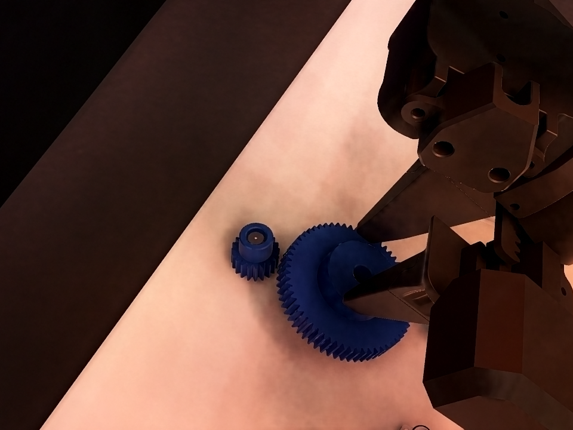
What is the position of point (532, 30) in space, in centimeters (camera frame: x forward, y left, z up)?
(26.4, -7.5, 5.6)

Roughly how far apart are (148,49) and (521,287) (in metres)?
0.318

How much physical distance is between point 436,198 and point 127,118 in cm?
19.6

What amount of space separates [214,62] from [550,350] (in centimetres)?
30.9

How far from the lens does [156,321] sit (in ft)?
1.271

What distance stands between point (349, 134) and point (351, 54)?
6.4cm

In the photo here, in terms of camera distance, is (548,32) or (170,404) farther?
(170,404)

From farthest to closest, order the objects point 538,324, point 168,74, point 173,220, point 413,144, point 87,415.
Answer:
point 168,74 → point 413,144 → point 173,220 → point 87,415 → point 538,324

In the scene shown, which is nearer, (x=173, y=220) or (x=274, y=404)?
(x=274, y=404)

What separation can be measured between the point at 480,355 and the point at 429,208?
0.124m

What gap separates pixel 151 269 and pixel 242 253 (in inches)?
1.87

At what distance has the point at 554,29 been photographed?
0.882ft

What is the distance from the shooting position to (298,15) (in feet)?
1.749

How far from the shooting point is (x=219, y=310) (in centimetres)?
39.3

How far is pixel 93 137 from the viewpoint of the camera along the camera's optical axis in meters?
0.461

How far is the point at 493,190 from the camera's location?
0.805ft

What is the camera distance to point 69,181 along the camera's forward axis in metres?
0.442

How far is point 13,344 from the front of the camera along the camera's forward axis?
0.383 m

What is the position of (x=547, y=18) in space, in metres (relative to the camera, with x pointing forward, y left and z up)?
(0.271, -0.082, 0.062)

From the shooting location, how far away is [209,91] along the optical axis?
0.488 metres

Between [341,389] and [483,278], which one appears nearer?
[483,278]

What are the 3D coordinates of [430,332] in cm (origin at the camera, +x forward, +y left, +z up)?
(25.6, -4.3, -3.5)

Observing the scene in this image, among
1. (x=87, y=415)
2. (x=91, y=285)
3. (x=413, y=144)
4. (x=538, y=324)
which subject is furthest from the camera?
(x=413, y=144)
